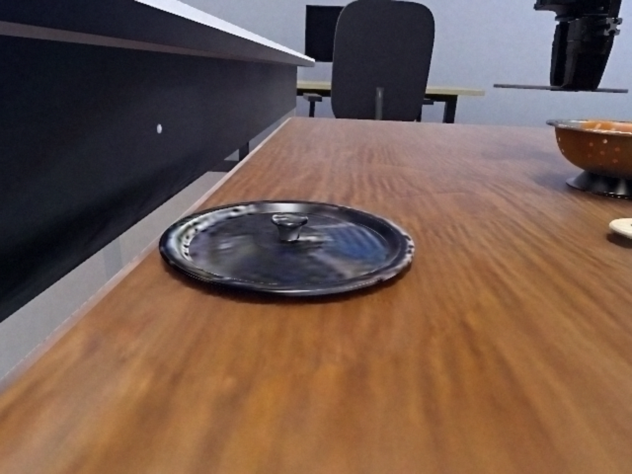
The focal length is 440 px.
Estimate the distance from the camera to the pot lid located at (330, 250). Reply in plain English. The distance from the camera to the pot lid located at (330, 250) is 16.8 cm.
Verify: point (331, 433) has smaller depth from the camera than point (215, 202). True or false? True
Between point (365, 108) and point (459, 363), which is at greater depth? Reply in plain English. Between point (365, 108) and point (459, 363), the object deeper in the scene is point (365, 108).
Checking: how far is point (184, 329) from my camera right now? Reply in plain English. Point (184, 329) sits 11.9 cm from the camera.
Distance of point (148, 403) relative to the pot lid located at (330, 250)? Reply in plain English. Measured in 3D, the distance from the pot lid located at (330, 250) to point (148, 403) is 9.0 cm.
